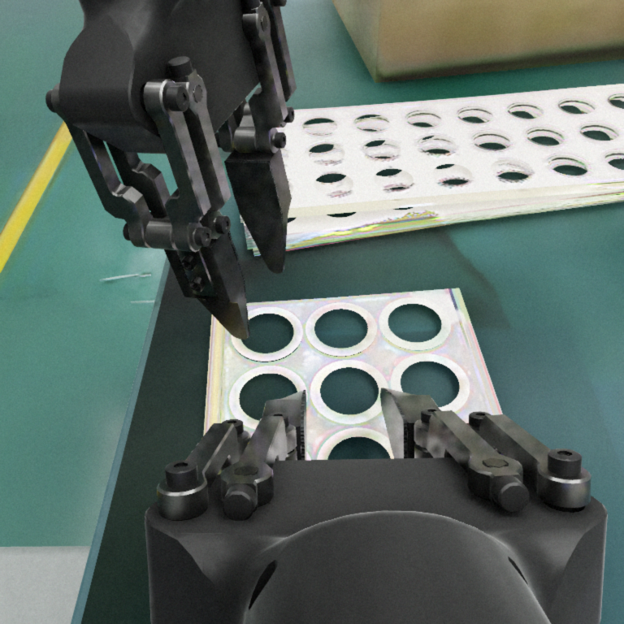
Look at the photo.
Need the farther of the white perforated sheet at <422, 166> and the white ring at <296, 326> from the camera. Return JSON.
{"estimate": "white perforated sheet"}

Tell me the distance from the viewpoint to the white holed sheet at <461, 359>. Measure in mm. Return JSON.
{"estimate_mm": 260}

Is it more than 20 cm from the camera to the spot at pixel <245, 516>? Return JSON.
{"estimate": false}

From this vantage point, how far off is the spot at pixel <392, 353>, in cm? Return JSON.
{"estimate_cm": 26.4}

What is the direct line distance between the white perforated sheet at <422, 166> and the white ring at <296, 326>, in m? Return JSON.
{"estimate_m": 0.145}

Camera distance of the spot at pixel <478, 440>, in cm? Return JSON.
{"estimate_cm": 13.6}

